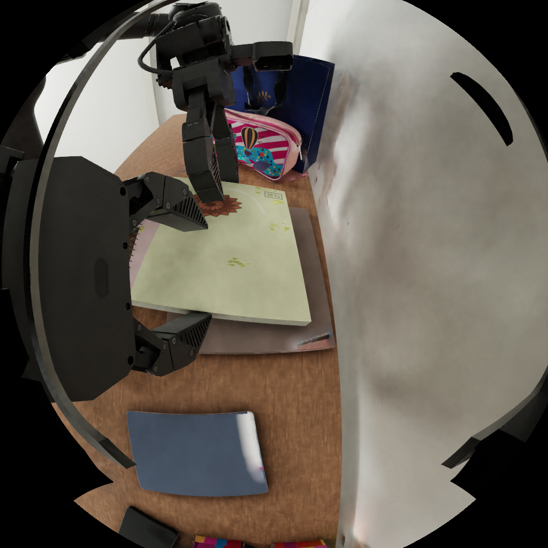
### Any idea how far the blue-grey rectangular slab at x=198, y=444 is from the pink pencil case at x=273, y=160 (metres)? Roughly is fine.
0.44m.

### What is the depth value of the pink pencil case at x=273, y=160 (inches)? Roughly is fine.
14in.

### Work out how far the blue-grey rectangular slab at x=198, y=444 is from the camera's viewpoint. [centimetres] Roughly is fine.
16cm.

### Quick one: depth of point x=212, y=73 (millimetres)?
137mm.

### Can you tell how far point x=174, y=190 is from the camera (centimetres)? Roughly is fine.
13cm.

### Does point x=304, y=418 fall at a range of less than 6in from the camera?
No.

